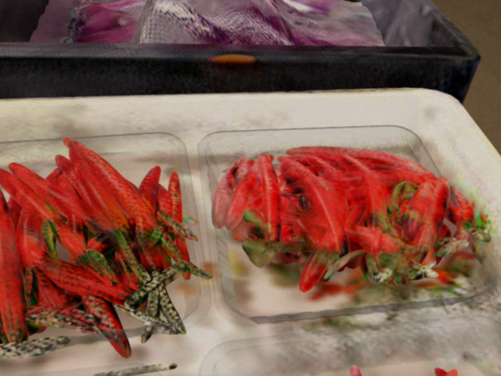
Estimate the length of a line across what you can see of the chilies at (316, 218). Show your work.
Actual size ~ 12.7 cm
Edge pixels: (217, 223), (472, 211)
Apparent size = sqrt((472 - 217)**2 + (223 - 211)**2) = 255 px
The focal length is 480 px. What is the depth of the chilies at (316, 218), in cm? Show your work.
Depth = focal length * actual size / apparent size = 480 * 12.7 / 255 = 23.9 cm
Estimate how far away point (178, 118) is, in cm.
27.1
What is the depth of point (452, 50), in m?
0.38
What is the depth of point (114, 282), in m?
0.20
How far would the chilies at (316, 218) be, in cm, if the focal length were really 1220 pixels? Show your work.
Depth = focal length * actual size / apparent size = 1220 * 12.7 / 255 = 60.8 cm
